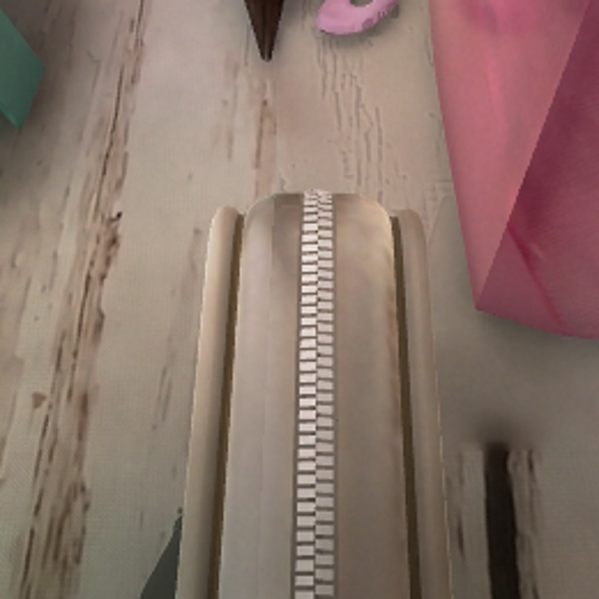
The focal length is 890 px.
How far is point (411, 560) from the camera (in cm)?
8.4
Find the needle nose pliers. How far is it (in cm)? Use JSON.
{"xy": [263, 26], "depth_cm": 33.6}
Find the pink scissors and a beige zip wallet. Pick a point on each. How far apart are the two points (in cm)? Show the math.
Pink scissors: pixel (351, 17), depth ≈ 33.6 cm
Beige zip wallet: pixel (270, 510), depth ≈ 8.5 cm
Difference across the image ≈ 12.1 cm
Depth difference = 33.6 − 8.5 = 25.1 cm
Total distance = √(difference across the image² + depth difference²) = √(12.1² + 25.1²) = 27.9 cm
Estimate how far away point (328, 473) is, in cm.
8.6
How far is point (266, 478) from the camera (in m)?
0.086
